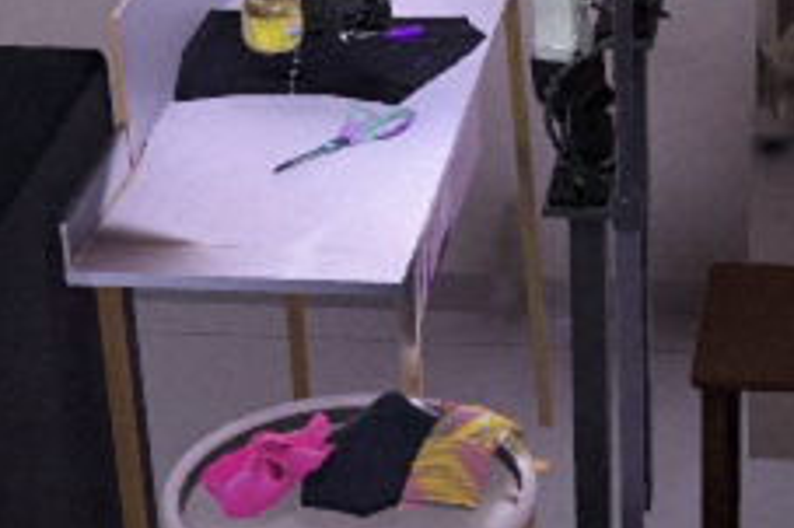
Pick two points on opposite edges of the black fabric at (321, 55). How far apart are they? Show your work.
Real size ≈ 35.5 cm
Endpoints: (182, 53), (464, 58)
Size in pixels = √((464 − 182)² + (58 − 53)²) = 282 px
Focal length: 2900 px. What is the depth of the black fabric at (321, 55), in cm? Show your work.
Distance from the camera = focal length × real size ÷ size in pixels = 2900 × 35.5 ÷ 282 = 365.1 cm
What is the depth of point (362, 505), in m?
3.065
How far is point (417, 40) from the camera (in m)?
3.751
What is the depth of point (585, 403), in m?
3.536
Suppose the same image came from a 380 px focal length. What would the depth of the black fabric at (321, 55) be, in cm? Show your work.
Distance from the camera = focal length × real size ÷ size in pixels = 380 × 35.5 ÷ 282 = 47.8 cm
